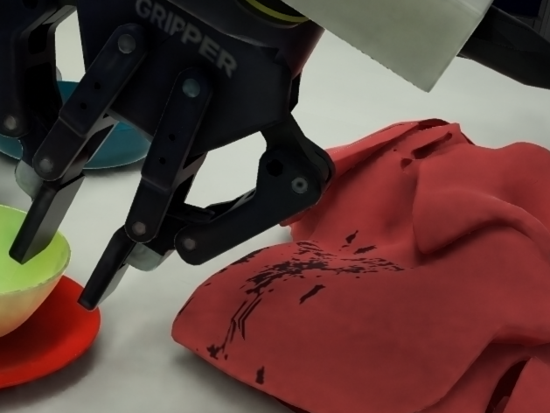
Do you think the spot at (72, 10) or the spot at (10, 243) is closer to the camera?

spot at (72, 10)

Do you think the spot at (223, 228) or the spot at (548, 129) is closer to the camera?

spot at (223, 228)

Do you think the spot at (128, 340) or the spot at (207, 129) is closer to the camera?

spot at (207, 129)

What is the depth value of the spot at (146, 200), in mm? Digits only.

283

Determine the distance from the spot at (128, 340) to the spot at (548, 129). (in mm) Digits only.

581

